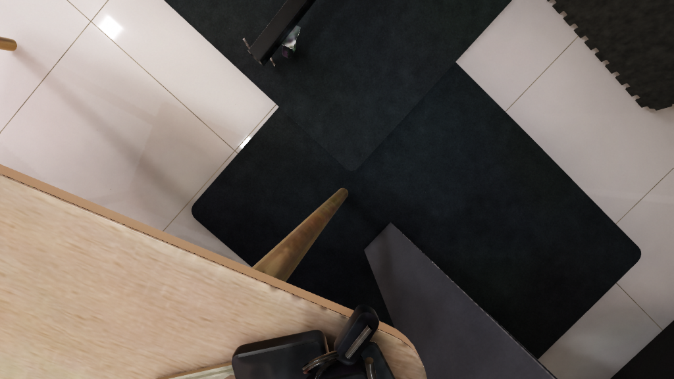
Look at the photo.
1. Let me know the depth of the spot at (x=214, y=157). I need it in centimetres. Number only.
86.1
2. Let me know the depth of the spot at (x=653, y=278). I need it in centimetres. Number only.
95.3
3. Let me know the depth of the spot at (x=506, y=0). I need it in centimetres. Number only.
82.8
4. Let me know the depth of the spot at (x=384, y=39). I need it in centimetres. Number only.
83.0
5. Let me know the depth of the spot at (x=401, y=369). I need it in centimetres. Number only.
13.0
